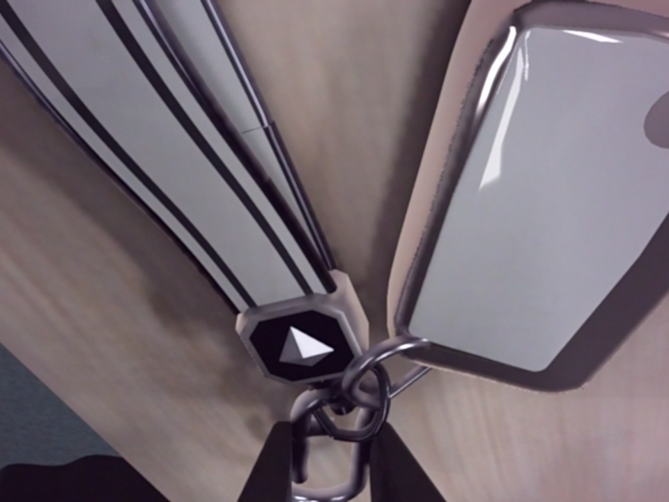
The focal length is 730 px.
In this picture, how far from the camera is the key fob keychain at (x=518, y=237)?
4in.
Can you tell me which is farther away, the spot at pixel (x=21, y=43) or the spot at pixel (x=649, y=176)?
The spot at pixel (x=649, y=176).
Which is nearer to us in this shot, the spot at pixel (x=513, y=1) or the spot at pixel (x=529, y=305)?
The spot at pixel (x=513, y=1).
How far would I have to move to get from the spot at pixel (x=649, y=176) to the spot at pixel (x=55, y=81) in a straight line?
3in.
